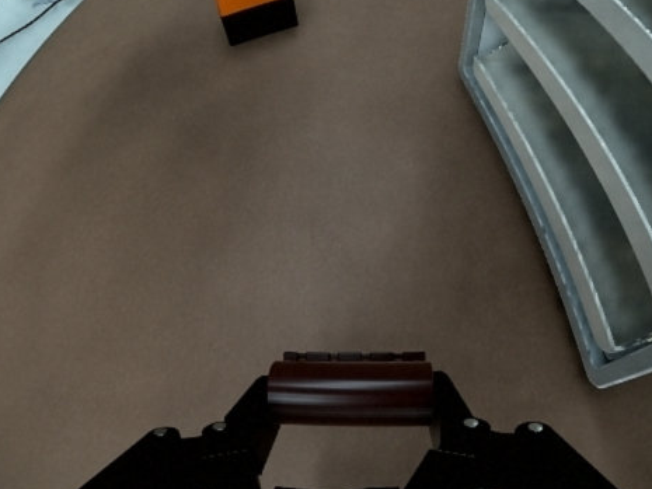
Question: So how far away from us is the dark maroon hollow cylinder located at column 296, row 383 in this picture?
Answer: approximately 14.2 cm

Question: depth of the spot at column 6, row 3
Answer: approximately 72.6 cm

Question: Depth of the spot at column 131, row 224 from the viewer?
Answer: approximately 30.6 cm

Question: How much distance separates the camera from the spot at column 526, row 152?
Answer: approximately 25.1 cm

